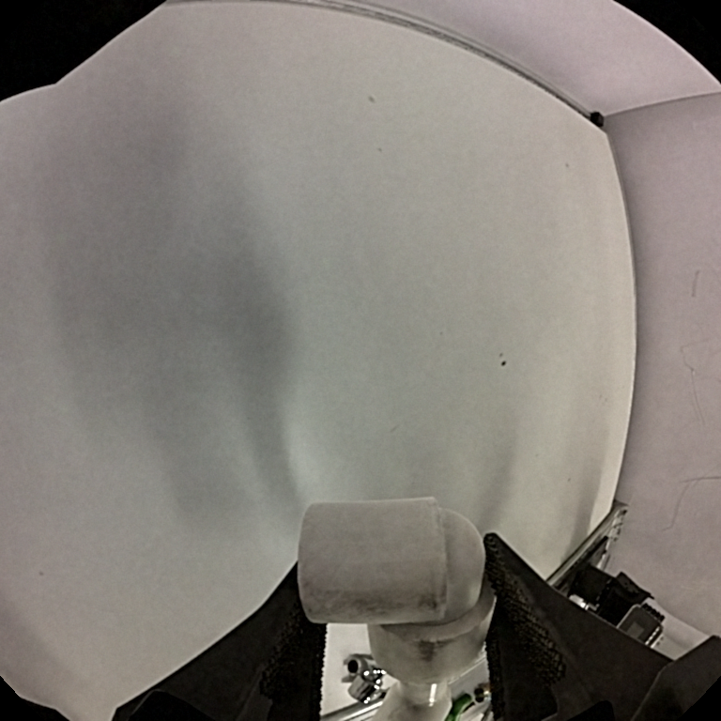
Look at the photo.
distance camera the silver chrome water faucet at (x=367, y=670)
Reply in plain English.
=> In this image, the depth of the silver chrome water faucet at (x=367, y=670) is roughly 22.1 centimetres.
distance camera the point at (x=382, y=299)
Reply in plain English.
=> In this image, the depth of the point at (x=382, y=299) is roughly 19.9 centimetres.
distance camera the white plastic pipe fitting at (x=342, y=564)
Reply in plain English.
=> In this image, the depth of the white plastic pipe fitting at (x=342, y=564) is roughly 6.0 centimetres.
